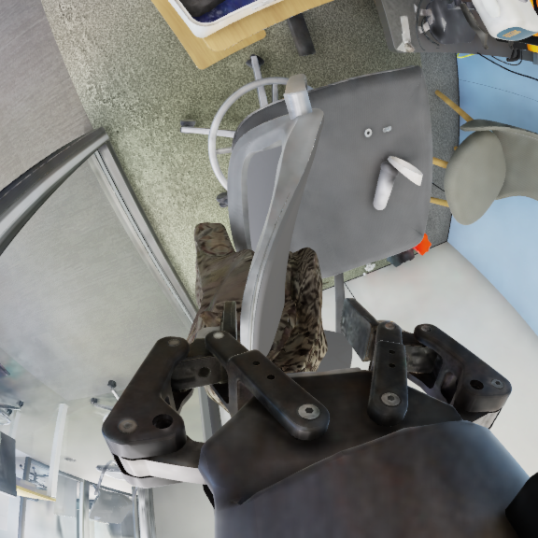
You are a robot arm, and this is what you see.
Can you confirm the spot at pixel (233, 232) lies to the right of the end effector? Answer yes or no.
Answer: No
Is the gripper more to the left than the white plastic basket at (202, 28) is? Answer yes or no.
Answer: No
how far to the office chair at (271, 185) from the fingertips
(Unit: cm)
Answer: 22.8 cm
Looking at the fingertips, which is closer: the spot at pixel (289, 185) or the spot at pixel (274, 146)?
Answer: The spot at pixel (289, 185)
